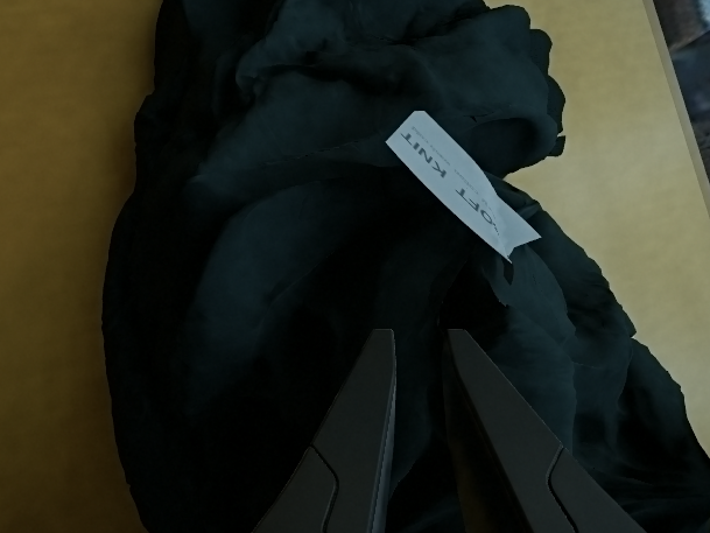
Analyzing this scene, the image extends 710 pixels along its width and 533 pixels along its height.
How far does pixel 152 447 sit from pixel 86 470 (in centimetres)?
7.9

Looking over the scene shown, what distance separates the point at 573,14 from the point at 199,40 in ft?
0.693

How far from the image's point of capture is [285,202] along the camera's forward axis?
0.140m

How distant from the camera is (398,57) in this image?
16.2 cm

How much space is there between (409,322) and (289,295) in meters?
0.036

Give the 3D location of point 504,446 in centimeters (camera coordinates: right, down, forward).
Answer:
(2.1, 2.5, 8.4)

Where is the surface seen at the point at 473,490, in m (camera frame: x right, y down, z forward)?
(0.019, 0.036, 0.094)

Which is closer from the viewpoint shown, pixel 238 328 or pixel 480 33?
pixel 238 328

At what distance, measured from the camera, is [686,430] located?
0.517 ft

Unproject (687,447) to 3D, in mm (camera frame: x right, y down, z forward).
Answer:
(86, 47, 152)

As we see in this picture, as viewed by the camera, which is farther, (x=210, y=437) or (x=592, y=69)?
(x=592, y=69)

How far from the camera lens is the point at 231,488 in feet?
0.542

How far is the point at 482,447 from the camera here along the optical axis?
8.7cm

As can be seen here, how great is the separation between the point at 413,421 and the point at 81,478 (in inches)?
6.15

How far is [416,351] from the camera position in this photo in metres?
0.135

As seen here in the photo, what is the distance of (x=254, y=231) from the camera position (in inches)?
5.54

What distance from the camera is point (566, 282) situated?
17.8cm

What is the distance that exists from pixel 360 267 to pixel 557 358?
0.180 ft

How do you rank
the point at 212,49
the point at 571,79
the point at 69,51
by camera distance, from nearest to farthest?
the point at 212,49 < the point at 69,51 < the point at 571,79

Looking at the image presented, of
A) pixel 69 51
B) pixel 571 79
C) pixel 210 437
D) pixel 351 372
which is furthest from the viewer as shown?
pixel 571 79

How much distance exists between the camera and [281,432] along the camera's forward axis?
157mm

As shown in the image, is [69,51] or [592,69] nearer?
[69,51]

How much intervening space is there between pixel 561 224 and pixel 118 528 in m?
0.238
